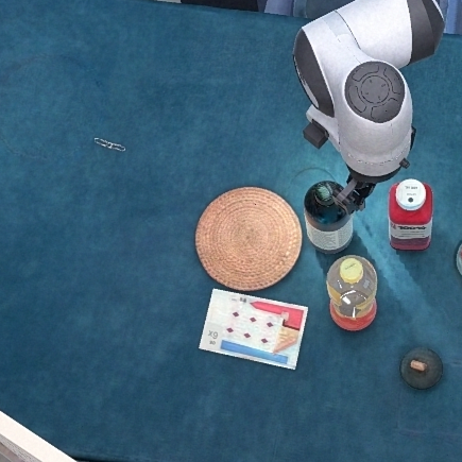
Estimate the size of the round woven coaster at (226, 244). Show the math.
Real size: about 15.4 cm
Edge pixels: (211, 276), (285, 201)
Apparent size = sqrt((285 - 211)^2 + (276 - 201)^2) = 105 px
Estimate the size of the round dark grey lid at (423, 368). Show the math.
Real size: about 6.1 cm
Edge pixels: (399, 368), (442, 368)
Apparent size = 442 - 399 = 43 px
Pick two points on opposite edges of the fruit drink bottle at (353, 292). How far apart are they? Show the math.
Real size: about 6.3 cm
Edge pixels: (328, 292), (375, 292)
Apparent size = 375 - 328 = 47 px
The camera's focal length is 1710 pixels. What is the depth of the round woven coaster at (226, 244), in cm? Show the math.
Depth = focal length * real size / apparent size = 1710 * 15.4 / 105 = 250.8 cm
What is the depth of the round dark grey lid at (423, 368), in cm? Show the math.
Depth = focal length * real size / apparent size = 1710 * 6.1 / 43 = 242.6 cm
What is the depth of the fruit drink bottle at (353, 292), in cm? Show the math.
Depth = focal length * real size / apparent size = 1710 * 6.3 / 47 = 229.2 cm
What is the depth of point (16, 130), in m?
2.587
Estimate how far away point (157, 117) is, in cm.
257.5
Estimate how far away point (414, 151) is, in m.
2.525
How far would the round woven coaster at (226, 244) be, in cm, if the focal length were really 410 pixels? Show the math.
Depth = focal length * real size / apparent size = 410 * 15.4 / 105 = 60.1 cm
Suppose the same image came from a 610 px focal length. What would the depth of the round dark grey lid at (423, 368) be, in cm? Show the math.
Depth = focal length * real size / apparent size = 610 * 6.1 / 43 = 86.5 cm
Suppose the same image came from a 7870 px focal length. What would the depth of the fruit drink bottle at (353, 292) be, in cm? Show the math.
Depth = focal length * real size / apparent size = 7870 * 6.3 / 47 = 1054.9 cm
